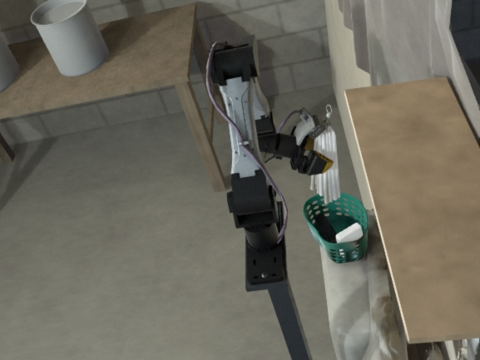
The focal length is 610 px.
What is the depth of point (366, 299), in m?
1.589
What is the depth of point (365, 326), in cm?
154.6
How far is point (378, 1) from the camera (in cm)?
116.8
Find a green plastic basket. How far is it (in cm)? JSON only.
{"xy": [334, 218], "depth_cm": 180.0}
